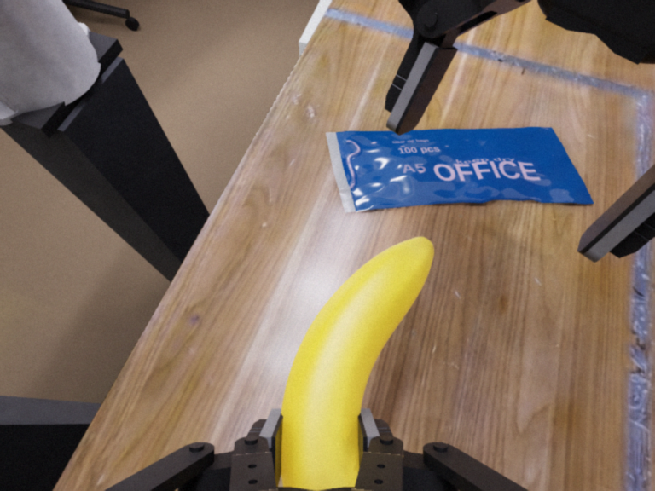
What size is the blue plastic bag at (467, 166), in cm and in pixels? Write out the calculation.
Physical size ≈ 29.0 cm
Opposite edges: (333, 172), (572, 163)
Apparent size = √((572 - 333)² + (172 - 163)²) = 239 px
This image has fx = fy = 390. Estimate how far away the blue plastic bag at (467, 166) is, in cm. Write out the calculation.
Depth = focal length · physical size / apparent size = 390 · 29.0 / 239 = 47.3 cm
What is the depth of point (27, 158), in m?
1.52
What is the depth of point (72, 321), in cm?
125.9
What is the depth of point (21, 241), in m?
1.38
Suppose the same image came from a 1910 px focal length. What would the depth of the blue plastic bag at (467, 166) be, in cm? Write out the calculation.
Depth = focal length · physical size / apparent size = 1910 · 29.0 / 239 = 231.8 cm
